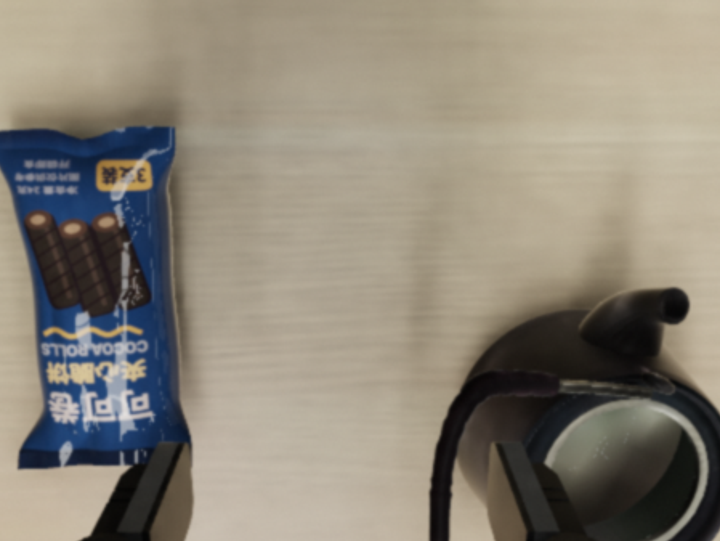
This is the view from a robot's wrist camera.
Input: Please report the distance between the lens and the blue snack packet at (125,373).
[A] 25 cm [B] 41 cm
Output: A
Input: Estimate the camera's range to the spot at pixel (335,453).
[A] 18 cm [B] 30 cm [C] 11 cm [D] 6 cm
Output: B
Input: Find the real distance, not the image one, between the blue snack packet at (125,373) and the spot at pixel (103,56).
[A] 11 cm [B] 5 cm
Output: A
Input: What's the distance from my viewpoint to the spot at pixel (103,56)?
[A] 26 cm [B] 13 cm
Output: A
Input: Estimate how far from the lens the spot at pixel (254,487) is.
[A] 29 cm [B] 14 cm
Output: A
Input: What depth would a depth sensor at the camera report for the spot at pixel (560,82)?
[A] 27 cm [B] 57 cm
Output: A
